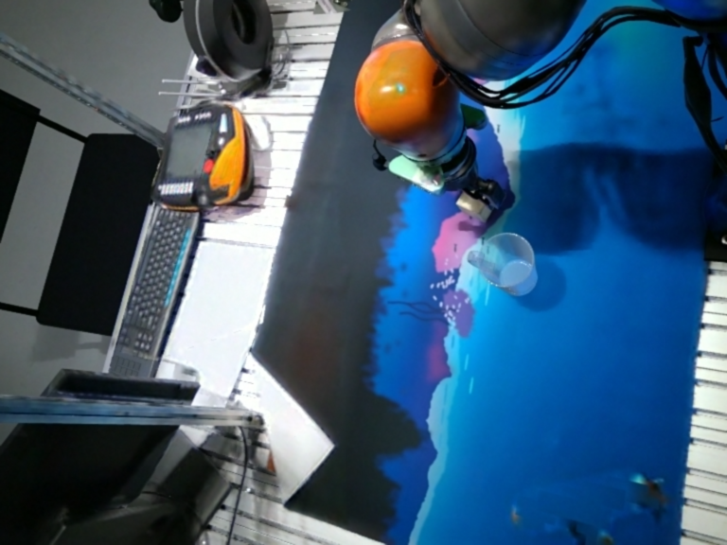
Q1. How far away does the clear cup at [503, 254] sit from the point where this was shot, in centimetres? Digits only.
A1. 106.4

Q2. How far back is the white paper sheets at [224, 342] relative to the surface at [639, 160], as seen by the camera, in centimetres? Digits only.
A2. 24.9

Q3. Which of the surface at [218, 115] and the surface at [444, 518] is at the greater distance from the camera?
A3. surface at [218, 115]

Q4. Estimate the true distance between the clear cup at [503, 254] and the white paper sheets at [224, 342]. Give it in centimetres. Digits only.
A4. 62.4

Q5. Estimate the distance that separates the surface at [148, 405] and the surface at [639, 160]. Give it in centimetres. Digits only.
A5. 92.5

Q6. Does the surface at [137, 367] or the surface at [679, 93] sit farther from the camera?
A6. surface at [137, 367]

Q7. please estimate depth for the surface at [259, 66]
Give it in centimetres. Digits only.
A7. 143.4

